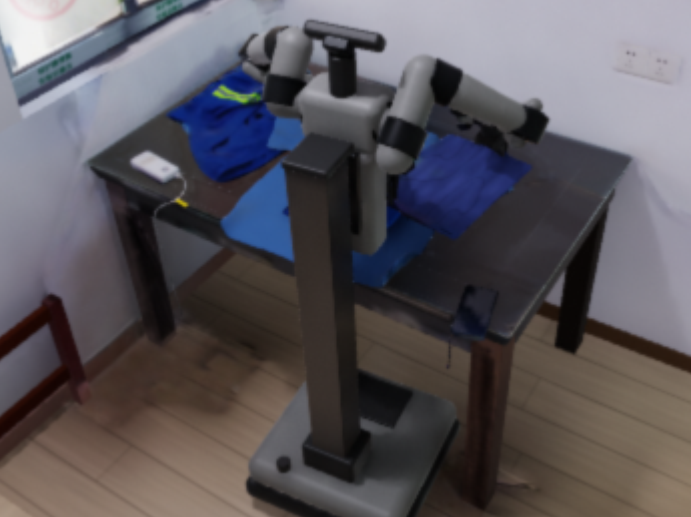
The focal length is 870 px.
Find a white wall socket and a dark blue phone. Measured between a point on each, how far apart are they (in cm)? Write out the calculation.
White wall socket: at (653, 69), depth ≈ 239.1 cm
Dark blue phone: at (465, 323), depth ≈ 202.6 cm
Difference across the image ≈ 86.5 cm
Depth difference = 239.1 − 202.6 = 36.5 cm
Straight-line distance = √(difference across the image² + depth difference²) = √(86.5² + 36.5²) = 93.9 cm
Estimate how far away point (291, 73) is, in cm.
189.0
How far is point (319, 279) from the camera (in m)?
1.958
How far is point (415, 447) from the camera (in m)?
2.466
